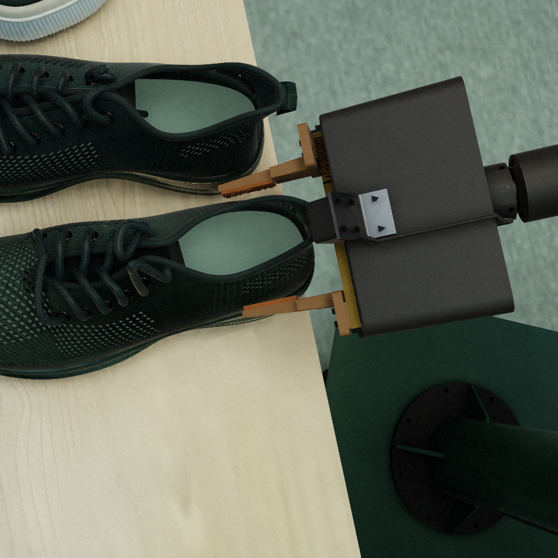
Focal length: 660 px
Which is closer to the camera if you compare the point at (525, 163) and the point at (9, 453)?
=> The point at (525, 163) and the point at (9, 453) differ in depth, and the closer of them is the point at (525, 163).
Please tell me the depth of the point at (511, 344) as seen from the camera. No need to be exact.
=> From where the picture was taken, the point at (511, 344) is about 117 cm away.
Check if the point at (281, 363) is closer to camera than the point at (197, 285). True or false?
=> false
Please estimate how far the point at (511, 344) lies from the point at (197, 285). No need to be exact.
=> The vector from the point at (511, 344) to the point at (197, 285) has a length of 90 cm.
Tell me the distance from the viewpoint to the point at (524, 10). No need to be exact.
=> The point at (524, 10) is at a depth of 157 cm.
